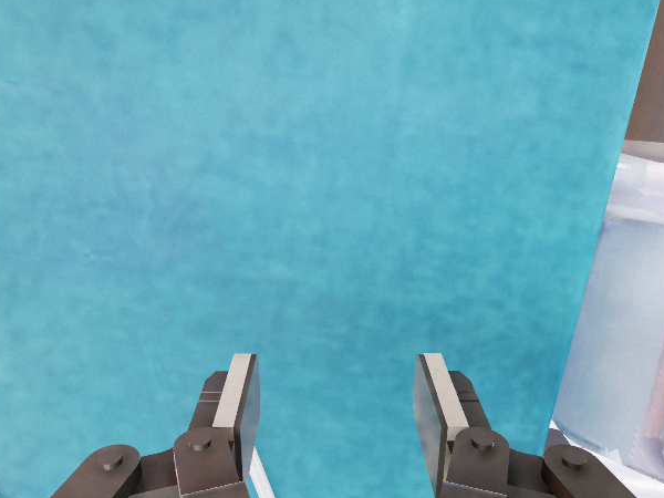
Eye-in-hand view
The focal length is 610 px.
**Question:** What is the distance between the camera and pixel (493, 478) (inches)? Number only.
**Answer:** 5.0

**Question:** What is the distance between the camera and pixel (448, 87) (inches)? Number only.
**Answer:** 15.5

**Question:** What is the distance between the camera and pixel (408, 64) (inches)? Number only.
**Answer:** 15.4

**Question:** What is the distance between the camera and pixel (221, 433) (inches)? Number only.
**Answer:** 5.5

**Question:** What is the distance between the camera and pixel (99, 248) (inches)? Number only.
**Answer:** 16.5

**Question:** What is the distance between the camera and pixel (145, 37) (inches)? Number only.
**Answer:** 15.4

